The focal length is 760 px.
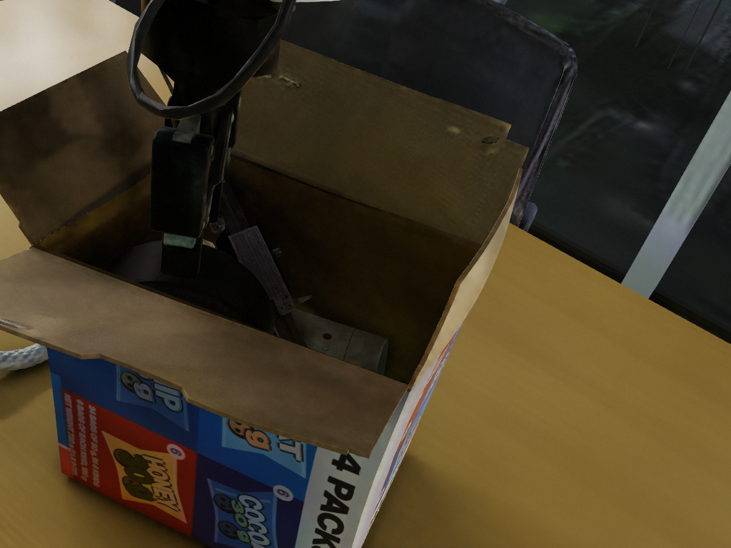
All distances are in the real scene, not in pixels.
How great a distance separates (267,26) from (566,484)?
1.629 ft

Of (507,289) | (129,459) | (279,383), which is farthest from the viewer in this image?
(507,289)

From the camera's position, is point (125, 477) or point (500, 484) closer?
point (125, 477)

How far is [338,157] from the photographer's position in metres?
0.56

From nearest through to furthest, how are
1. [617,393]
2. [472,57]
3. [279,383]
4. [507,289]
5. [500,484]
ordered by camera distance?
[279,383] < [500,484] < [617,393] < [507,289] < [472,57]

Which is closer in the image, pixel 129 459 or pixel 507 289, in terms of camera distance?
pixel 129 459

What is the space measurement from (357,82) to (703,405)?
0.53 metres

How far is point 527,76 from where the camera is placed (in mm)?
1031

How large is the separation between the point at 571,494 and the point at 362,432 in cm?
39.7

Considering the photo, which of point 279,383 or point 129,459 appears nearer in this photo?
point 279,383

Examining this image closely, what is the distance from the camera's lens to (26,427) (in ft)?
2.03

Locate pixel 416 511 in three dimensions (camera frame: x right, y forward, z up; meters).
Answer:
(0.043, 0.635, -0.198)

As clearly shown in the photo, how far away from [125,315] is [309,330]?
195mm

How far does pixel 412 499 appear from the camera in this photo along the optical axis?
643 mm

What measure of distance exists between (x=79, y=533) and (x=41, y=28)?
859 millimetres

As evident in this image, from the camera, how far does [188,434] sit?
50.1 cm

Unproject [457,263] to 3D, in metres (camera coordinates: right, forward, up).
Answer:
(0.068, 0.556, 0.008)

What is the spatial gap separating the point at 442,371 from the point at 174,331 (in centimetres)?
41.3

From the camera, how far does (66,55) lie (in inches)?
43.32

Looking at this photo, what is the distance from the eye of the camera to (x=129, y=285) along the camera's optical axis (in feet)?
1.44

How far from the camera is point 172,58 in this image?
37.8cm

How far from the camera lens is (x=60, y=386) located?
526 millimetres

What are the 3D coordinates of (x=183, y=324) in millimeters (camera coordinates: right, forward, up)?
(-99, 411, -27)
